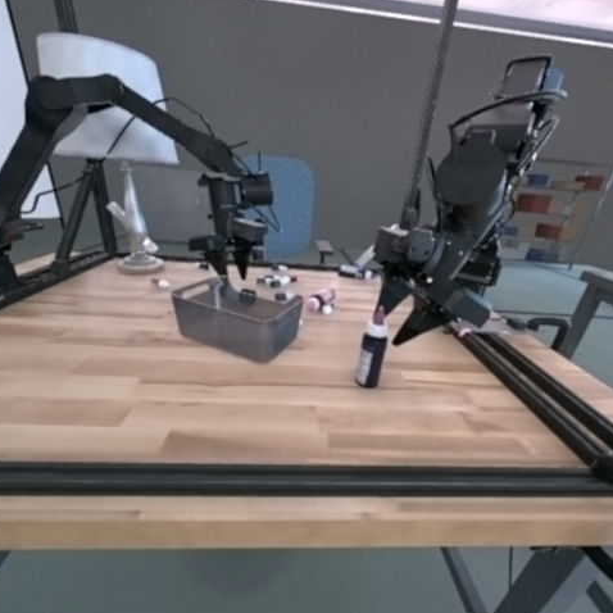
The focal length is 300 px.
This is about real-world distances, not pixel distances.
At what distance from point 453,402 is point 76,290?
0.774m

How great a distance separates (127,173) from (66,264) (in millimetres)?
259

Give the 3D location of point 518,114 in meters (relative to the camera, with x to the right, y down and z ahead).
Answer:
(0.236, -0.213, 0.334)

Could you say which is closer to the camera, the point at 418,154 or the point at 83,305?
the point at 83,305

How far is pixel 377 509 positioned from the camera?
259 millimetres

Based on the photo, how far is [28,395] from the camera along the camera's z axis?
0.356 metres

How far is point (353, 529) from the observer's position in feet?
0.842

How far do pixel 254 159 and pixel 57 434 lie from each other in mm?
1687

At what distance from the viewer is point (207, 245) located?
554 millimetres

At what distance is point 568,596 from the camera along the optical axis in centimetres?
44.9

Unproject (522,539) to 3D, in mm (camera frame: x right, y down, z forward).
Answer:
(206, 222, 275)

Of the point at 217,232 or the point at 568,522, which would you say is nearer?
the point at 568,522

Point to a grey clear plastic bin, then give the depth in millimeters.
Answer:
[223, 326], 446 millimeters

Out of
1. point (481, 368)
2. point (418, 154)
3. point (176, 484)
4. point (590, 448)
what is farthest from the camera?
point (418, 154)

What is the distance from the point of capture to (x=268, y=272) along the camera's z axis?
35.41 inches

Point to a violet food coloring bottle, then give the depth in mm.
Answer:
(372, 353), 393 mm

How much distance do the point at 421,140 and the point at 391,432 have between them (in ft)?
2.556

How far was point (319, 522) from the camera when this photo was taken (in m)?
0.251

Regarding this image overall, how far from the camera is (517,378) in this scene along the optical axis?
43.9 cm
